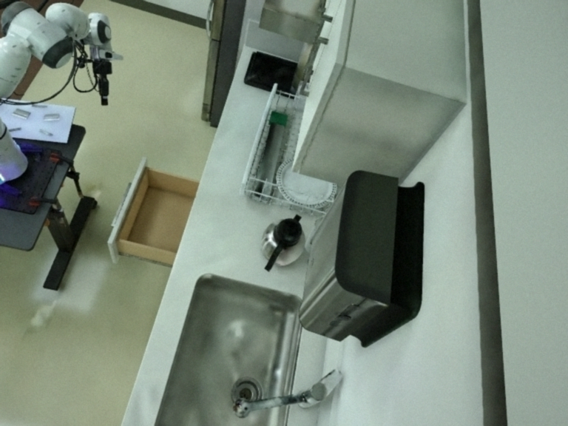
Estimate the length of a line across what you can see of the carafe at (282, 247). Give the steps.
Actual size ≈ 17.3 cm
Edge pixels: (273, 222), (289, 264)
Apparent size = sqrt((289 - 273)^2 + (264 - 222)^2) = 45 px
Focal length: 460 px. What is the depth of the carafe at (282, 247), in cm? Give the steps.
Depth = focal length * actual size / apparent size = 460 * 17.3 / 45 = 176.8 cm
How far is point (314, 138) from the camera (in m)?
1.302
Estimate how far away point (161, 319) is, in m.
1.622
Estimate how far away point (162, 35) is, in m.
3.405
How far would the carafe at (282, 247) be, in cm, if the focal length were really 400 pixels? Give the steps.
Depth = focal length * actual size / apparent size = 400 * 17.3 / 45 = 153.8 cm
